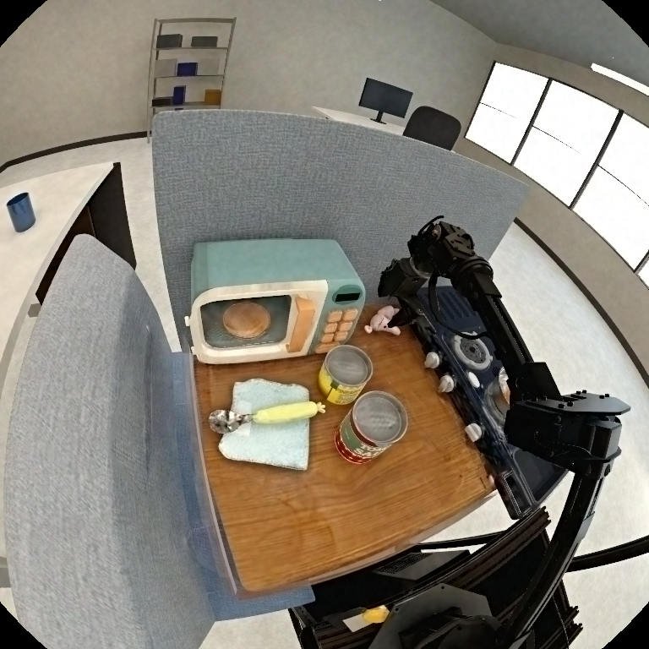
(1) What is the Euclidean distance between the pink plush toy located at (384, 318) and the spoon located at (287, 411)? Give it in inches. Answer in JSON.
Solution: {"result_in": 9.8}
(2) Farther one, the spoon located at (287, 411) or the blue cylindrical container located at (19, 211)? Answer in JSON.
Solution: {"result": "blue cylindrical container"}
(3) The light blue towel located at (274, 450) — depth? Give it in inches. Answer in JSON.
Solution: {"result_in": 13.0}
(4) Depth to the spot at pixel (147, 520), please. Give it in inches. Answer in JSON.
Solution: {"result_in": 10.1}
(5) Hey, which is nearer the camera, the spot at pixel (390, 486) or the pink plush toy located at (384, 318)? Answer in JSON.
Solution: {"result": "spot at pixel (390, 486)"}
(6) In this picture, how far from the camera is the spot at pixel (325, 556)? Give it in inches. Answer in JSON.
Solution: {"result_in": 10.4}
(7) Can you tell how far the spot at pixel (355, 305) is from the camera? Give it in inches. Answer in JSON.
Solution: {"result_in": 15.0}
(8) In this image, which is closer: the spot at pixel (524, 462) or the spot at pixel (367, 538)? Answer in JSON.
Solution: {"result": "spot at pixel (367, 538)"}
